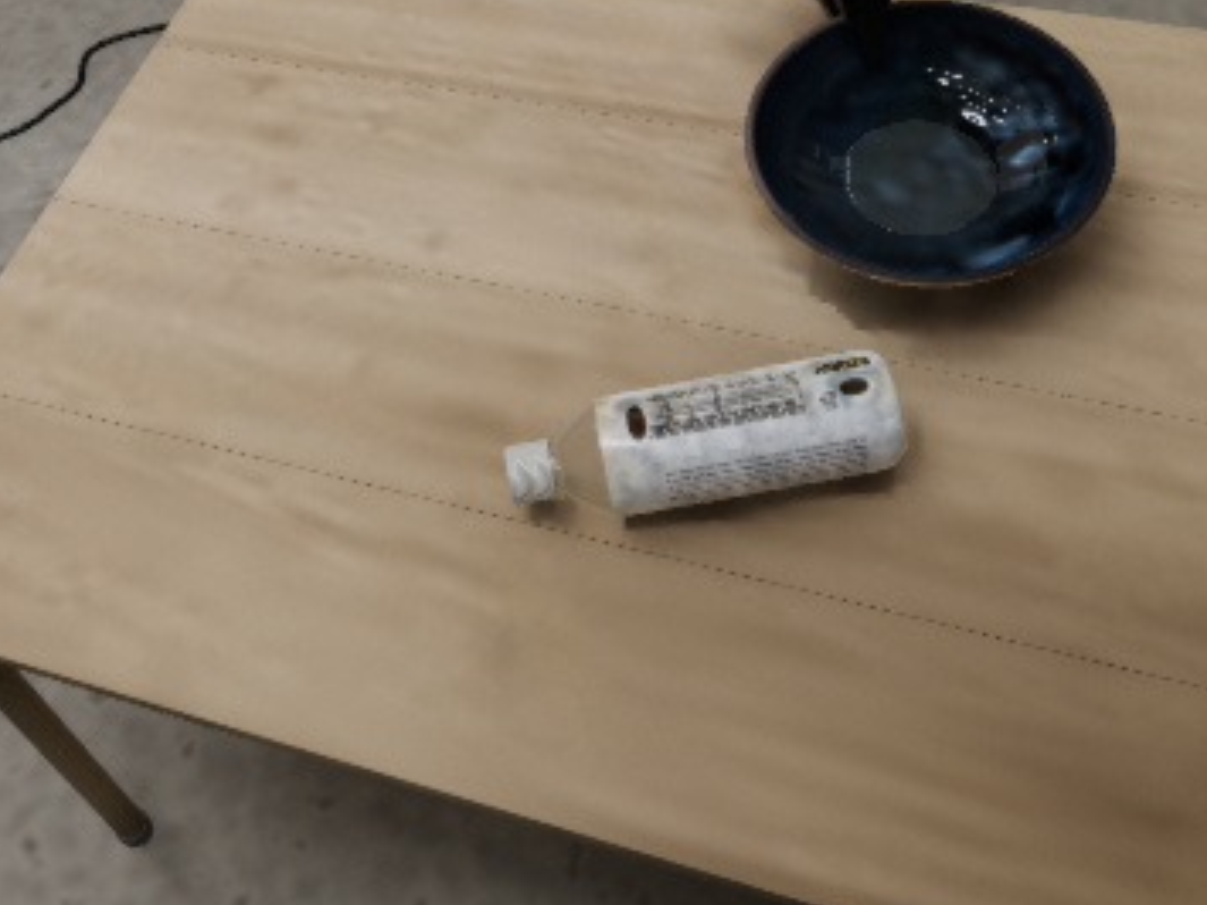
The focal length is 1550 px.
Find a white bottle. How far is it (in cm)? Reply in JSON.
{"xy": [715, 416], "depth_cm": 80.2}
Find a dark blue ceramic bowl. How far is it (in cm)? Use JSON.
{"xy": [943, 141], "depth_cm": 92.4}
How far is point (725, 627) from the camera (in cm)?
79.9
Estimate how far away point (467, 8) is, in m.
1.11
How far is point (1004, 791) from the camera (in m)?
0.73
